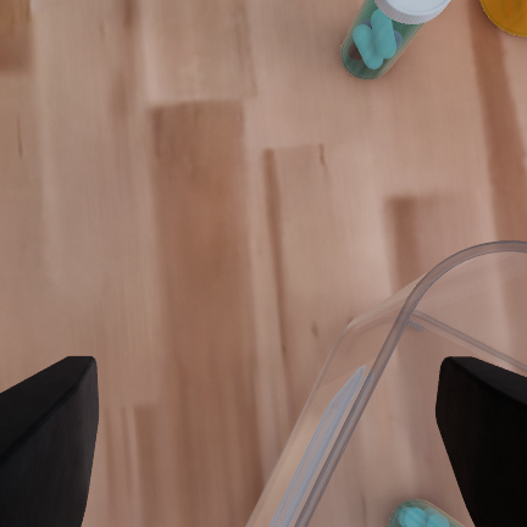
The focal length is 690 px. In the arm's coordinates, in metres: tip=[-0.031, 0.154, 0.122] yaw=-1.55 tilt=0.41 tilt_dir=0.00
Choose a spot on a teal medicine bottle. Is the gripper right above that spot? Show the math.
Teal medicine bottle: pixel (380, 45)
Spot straight below the gripper: (218, 355)
Offset right in the image ≈ 0.055 m
Offset up in the image ≈ 0.111 m
Image right, in the arm's axes = (cos(yaw), sin(yaw)) = (cos(-1.55), sin(-1.55)) = (0.021, -1.000)
Image up, in the arm's axes = (-sin(yaw), cos(yaw)) = (1.000, 0.021)
Move = offset right · image right + offset up · image up = 0.055 · (0.021, -1.000) + 0.111 · (1.000, 0.021) = (0.112, -0.053) m
Goal = tip + move = (-0.031, 0.154) + (0.112, -0.053) = (0.081, 0.101) m
Length of the move = √(0.112² + (-0.053)²) = 0.124 m
Lined up (within 0.02 m)? 0.124 ≥ 0.02, so no
